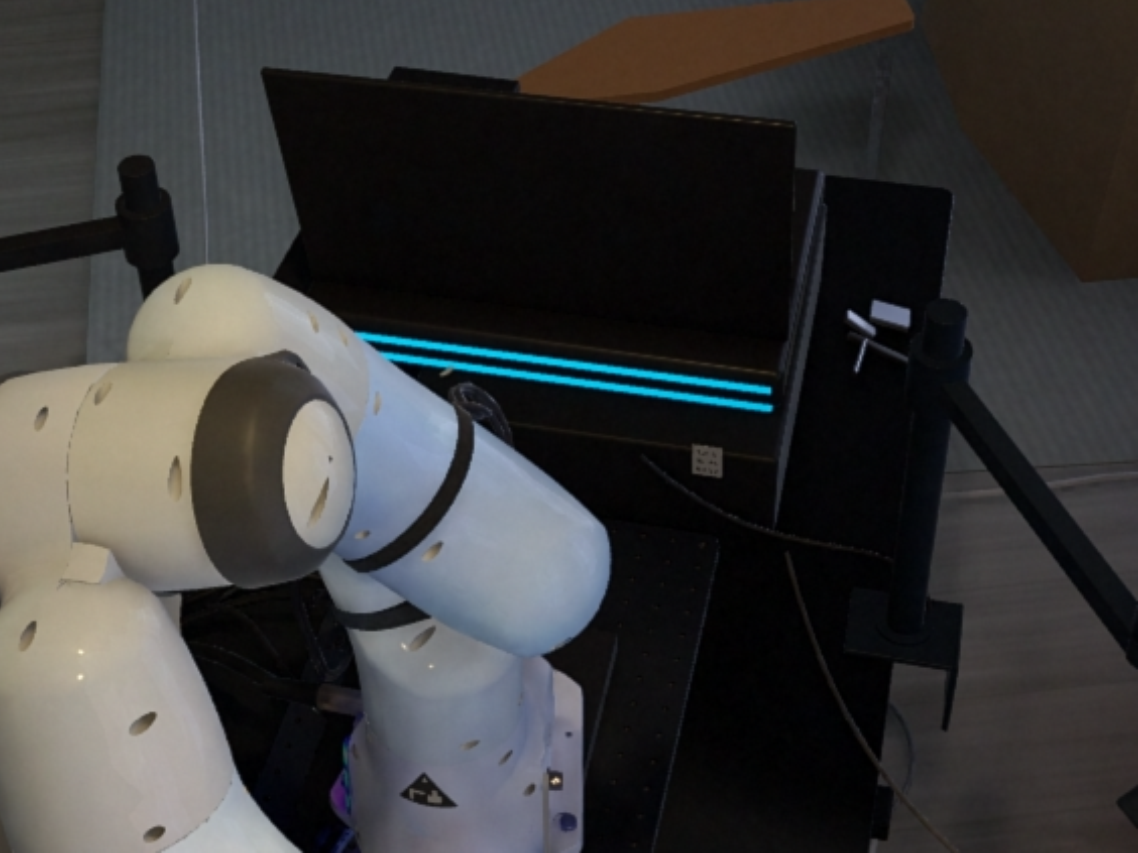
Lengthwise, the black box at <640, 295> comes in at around 0.5m.
